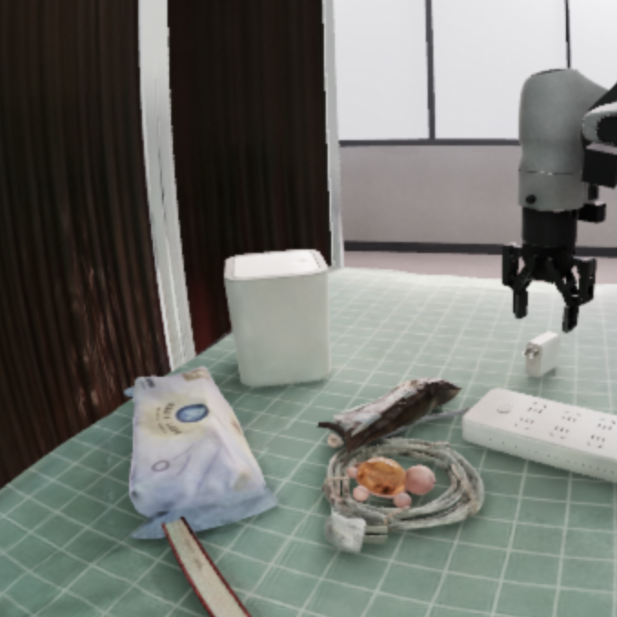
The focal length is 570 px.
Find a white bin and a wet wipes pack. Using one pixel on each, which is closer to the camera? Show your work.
White bin: at (262, 304), depth ≈ 72.1 cm
Wet wipes pack: at (224, 477), depth ≈ 49.6 cm
Comparison: 49.6 < 72.1
Closer to the camera: wet wipes pack
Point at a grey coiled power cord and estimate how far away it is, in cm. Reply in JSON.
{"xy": [346, 536], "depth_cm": 44.1}
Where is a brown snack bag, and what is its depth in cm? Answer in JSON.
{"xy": [363, 424], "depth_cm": 59.8}
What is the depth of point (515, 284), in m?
0.772
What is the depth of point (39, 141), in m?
0.630
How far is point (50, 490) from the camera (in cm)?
50.3
